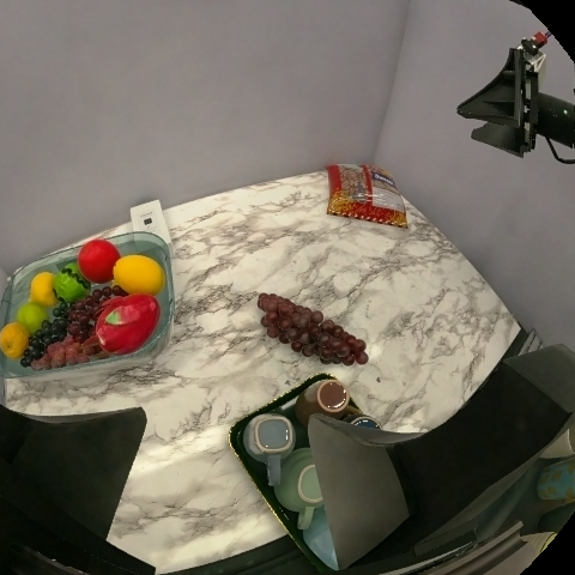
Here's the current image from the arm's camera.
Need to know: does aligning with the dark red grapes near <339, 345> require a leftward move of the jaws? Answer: No
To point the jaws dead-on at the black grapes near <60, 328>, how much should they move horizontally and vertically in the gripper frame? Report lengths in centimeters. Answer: Go 32.6 centimeters left and 12.7 centimeters down.
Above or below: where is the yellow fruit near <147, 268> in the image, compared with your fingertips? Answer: In the image, the yellow fruit near <147, 268> is above the fingertips.
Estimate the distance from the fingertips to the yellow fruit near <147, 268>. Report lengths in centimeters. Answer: I'd put it at 33.4 centimeters.
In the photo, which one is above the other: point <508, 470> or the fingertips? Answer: The fingertips appear above point <508, 470> in the photo.
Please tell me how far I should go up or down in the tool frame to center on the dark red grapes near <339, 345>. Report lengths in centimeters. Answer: The gripper should go 13.3 centimeters down.
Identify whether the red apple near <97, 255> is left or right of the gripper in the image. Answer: Should be left.
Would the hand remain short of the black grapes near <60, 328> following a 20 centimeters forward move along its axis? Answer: Yes
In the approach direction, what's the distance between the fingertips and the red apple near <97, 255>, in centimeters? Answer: Estimated 30.0 centimeters.
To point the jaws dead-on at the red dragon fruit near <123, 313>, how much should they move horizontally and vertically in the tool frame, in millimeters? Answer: Shift 166 millimeters left and 75 millimeters down.
